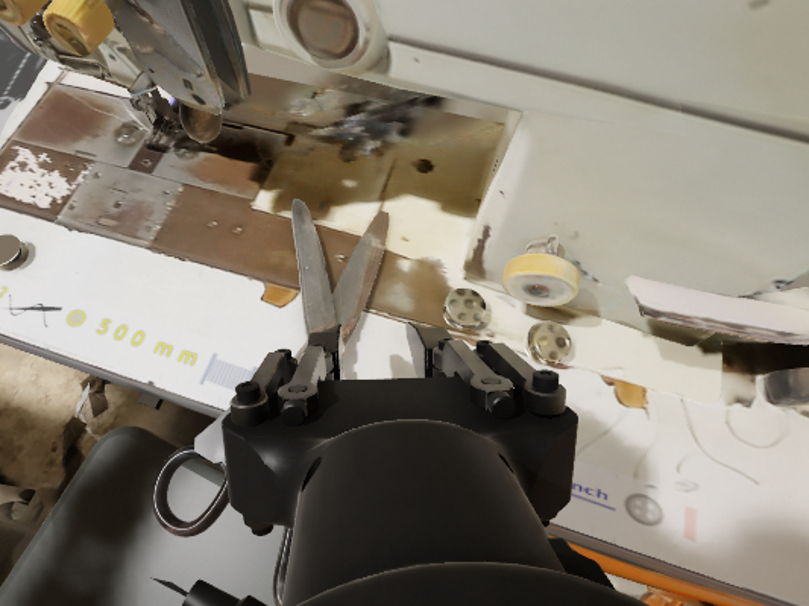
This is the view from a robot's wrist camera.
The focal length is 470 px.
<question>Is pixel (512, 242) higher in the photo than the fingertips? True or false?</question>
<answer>True.</answer>
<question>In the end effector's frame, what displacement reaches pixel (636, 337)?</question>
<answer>You'd move 16 cm to the right, 2 cm down and 4 cm forward.</answer>
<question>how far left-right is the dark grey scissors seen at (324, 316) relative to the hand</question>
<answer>From here, 3 cm to the left.</answer>
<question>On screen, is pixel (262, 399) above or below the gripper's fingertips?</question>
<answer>Pixel (262, 399) appears below the gripper's fingertips in the photo.</answer>
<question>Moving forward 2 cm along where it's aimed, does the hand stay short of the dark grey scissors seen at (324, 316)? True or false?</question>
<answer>True</answer>
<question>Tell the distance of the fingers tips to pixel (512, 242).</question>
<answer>About 9 cm from pixel (512, 242).</answer>
